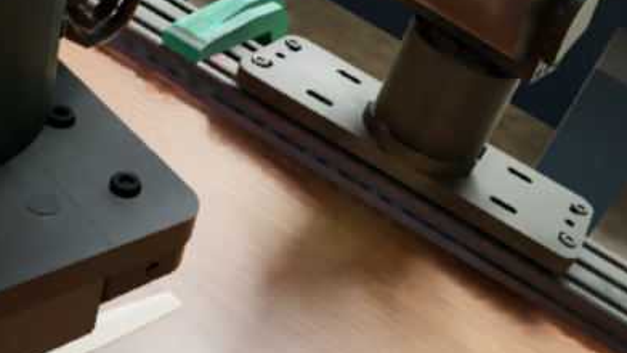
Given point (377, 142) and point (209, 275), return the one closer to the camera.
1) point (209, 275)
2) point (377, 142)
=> 1) point (209, 275)
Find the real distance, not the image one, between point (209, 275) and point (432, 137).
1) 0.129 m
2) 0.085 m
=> 1) 0.129 m
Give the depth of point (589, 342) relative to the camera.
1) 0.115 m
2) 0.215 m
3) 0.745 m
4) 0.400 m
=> 4) 0.400 m
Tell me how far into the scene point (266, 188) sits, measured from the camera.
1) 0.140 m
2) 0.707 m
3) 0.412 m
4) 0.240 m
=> 3) 0.412 m
